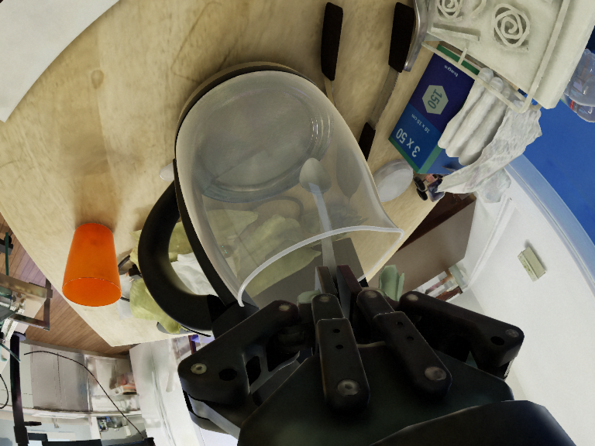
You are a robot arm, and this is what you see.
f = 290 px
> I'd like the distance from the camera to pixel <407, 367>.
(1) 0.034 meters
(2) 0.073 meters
(2)
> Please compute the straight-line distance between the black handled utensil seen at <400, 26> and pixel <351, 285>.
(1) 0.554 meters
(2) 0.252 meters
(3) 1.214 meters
(2)
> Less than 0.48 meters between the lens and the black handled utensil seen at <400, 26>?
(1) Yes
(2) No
(1)
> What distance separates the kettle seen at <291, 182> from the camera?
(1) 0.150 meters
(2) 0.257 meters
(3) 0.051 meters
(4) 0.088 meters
(1)
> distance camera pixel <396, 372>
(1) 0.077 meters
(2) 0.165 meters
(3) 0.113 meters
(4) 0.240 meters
(1)
